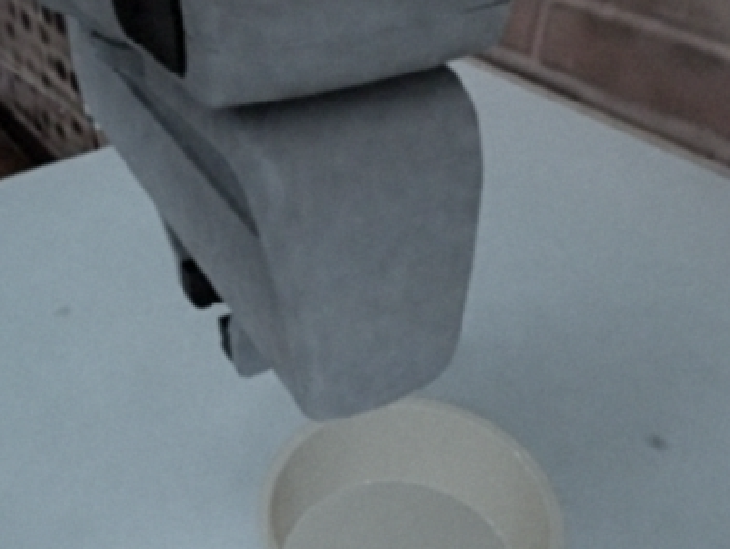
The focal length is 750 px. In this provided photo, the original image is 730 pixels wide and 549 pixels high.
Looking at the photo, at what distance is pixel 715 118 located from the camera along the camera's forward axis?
56.9cm

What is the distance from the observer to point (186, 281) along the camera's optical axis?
0.272 m

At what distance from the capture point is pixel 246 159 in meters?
0.137

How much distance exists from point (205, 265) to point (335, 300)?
7.0 centimetres

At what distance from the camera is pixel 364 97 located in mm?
147

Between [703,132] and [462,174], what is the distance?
0.491m

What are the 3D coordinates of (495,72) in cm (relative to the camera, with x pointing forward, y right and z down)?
(71.1, 11.8, -18.4)

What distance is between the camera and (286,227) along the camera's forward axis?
13.7 centimetres

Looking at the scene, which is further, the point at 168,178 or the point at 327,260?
the point at 168,178

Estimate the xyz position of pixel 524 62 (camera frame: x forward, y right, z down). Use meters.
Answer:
(0.683, 0.138, -0.184)

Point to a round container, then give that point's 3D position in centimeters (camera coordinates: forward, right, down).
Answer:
(406, 497), at (32.0, 1.8, 9.6)

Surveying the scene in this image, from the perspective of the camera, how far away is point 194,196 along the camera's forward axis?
7.81 inches

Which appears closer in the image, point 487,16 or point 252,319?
point 487,16

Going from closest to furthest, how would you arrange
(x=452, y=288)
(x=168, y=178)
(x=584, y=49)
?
(x=452, y=288)
(x=168, y=178)
(x=584, y=49)

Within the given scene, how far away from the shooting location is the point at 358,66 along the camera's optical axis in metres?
0.133

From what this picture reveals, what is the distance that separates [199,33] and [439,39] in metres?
0.044

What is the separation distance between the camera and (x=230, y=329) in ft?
0.779

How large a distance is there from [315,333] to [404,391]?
0.034 metres
